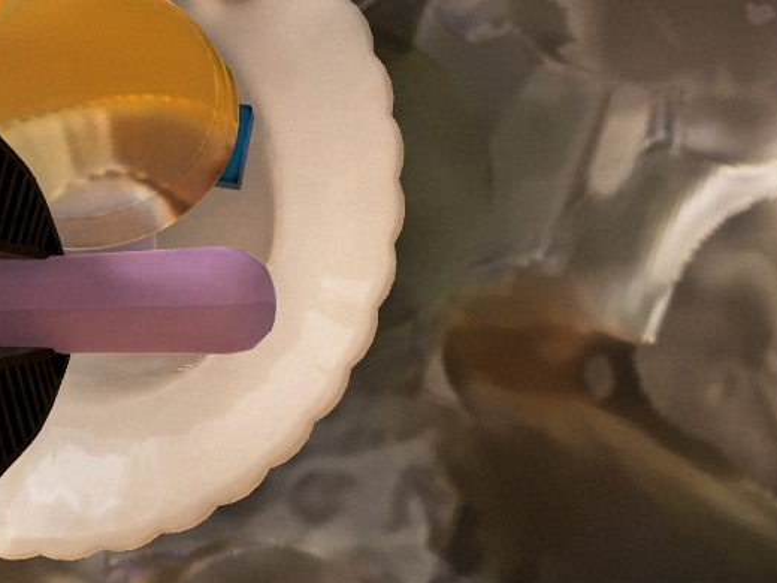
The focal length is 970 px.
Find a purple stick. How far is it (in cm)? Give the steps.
Pixel: (215, 289)
Edges: (119, 253), (119, 354)
Apparent size = 354 - 253 = 101 px
Real size ~ 1.7 cm
Depth = focal length * real size / apparent size = 970 * 1.7 / 101 = 16.3 cm
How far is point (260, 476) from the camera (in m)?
0.199
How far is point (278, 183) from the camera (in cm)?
21.8
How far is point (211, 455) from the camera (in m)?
0.205
